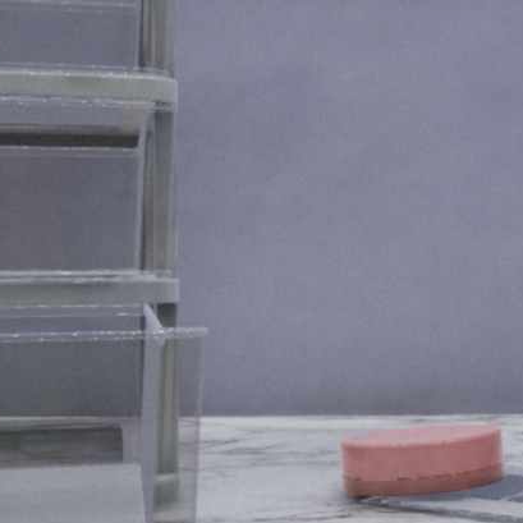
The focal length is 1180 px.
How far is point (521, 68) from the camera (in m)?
0.606
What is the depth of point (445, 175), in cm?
60.4
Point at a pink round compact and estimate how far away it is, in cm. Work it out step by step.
Pixel: (431, 468)
Edges: (341, 467), (503, 453)
Apparent size = √((503 − 341)² + (467 − 453)²) = 163 px
Actual size ≈ 5.5 cm
Depth = focal length × actual size / apparent size = 1180 × 5.5 / 163 = 39.8 cm
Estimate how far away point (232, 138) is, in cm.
60.3
